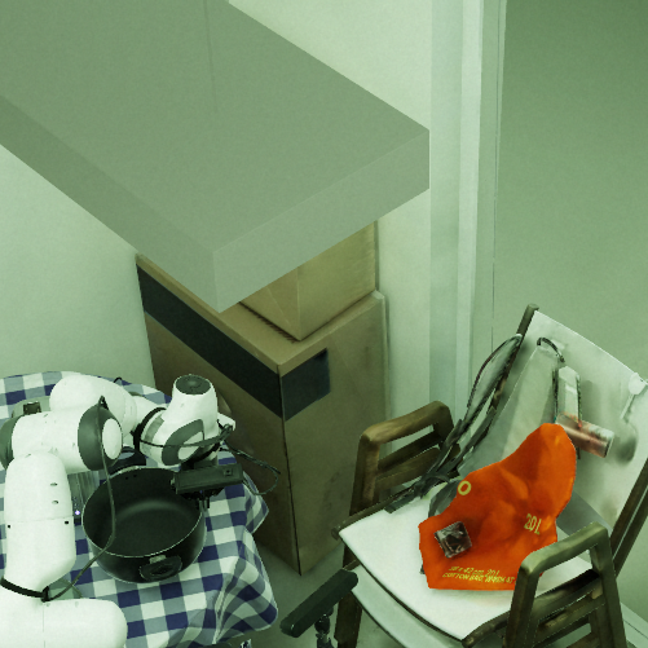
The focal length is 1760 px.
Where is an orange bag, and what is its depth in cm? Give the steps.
Position in the image: (515, 516)
Edges: (436, 588), (573, 446)
Size in pixels = √((573 − 436)² + (588 − 446)²) = 197 px
Actual size ≈ 43.0 cm
Depth = focal length × actual size / size in pixels = 1760 × 43.0 / 197 = 384.2 cm
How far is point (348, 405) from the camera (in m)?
4.367
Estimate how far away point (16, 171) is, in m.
3.921
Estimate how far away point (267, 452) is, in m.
4.353
